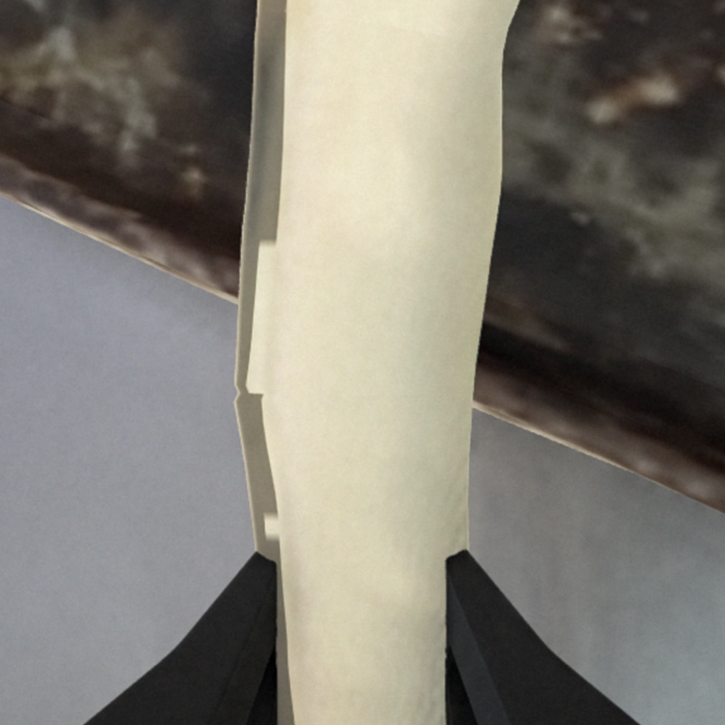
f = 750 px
[request] what depth is the surface at 663,478 at
Options: 50.6 cm | 27.7 cm | 8.3 cm | 15.2 cm
[reply] 15.2 cm
[request] How far does the camera sit from the surface at 508,644?
Options: 8.0 cm | 11.8 cm
[reply] 8.0 cm
[request] the surface at 302,669 further than 5 cm from cam
Options: Yes | No
[reply] Yes
[request] How much larger is the depth of the surface at 198,458 than that of the surface at 513,280?
Options: 13.6 cm | 4.2 cm | 7.5 cm | 24.6 cm
[reply] 7.5 cm
[request] Give me the depth of the surface at 569,711.
Options: 6.8 cm | 3.9 cm
[reply] 6.8 cm
[request] dist the surface at 508,644 to the surface at 714,530?
Options: 23.3 cm | 15.3 cm
[reply] 15.3 cm
